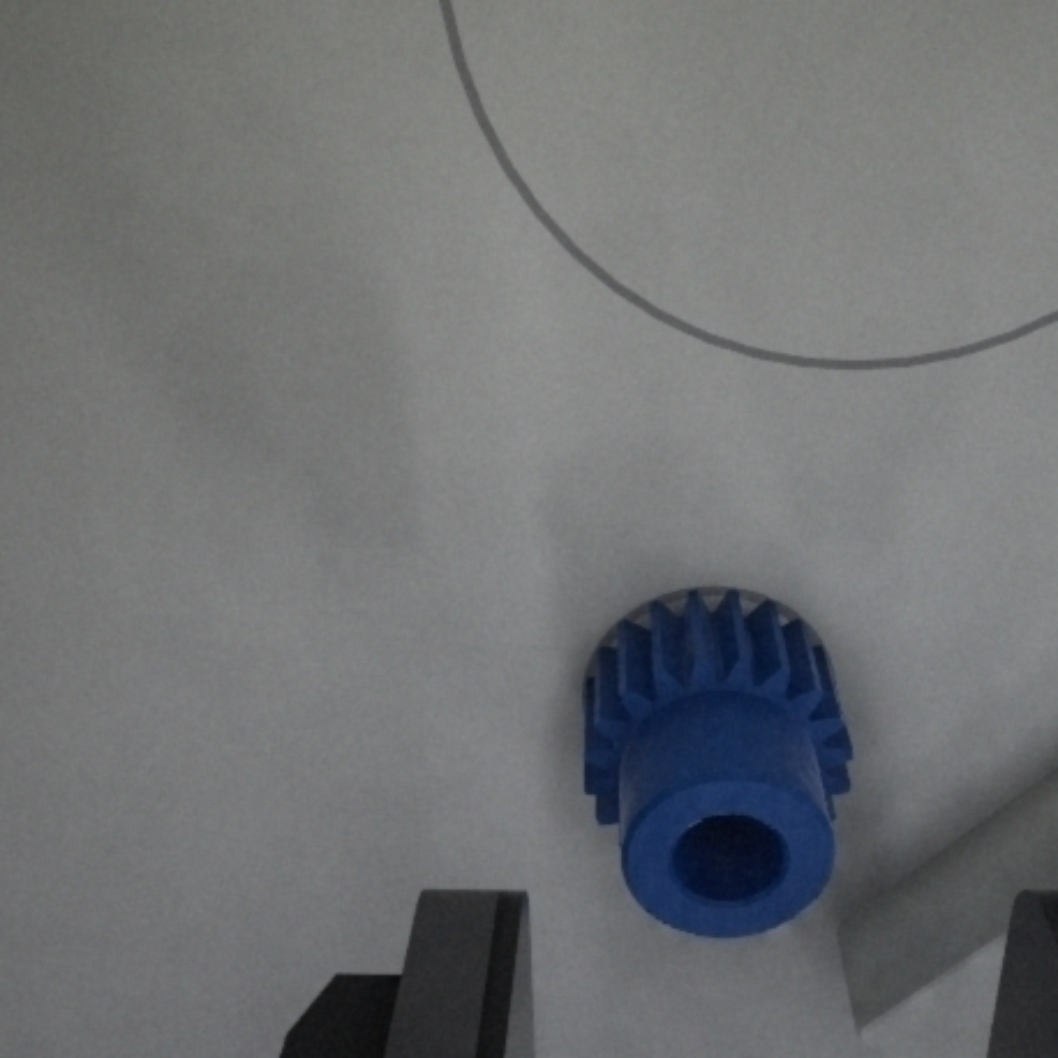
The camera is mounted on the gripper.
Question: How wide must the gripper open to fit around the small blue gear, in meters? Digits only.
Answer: 0.021

